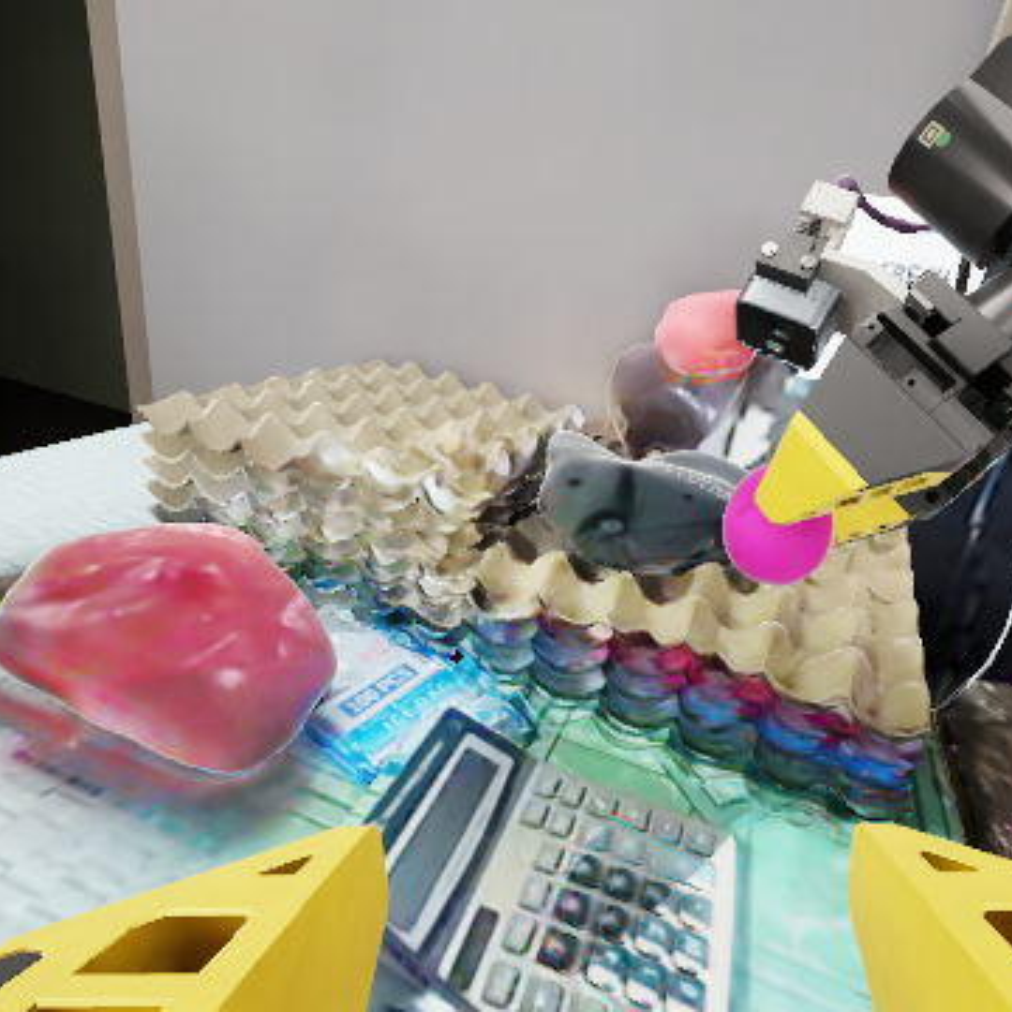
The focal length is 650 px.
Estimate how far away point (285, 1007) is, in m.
0.06
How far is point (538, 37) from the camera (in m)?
0.59
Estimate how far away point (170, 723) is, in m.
0.32
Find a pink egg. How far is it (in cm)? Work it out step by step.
Pixel: (780, 558)
Edge pixels: (731, 500), (817, 566)
Size in pixels = √((817 − 731)² + (566 − 500)²) = 108 px
Real size ≈ 4.2 cm
Depth = focal length × real size ÷ size in pixels = 650 × 4.2 ÷ 108 = 25.3 cm
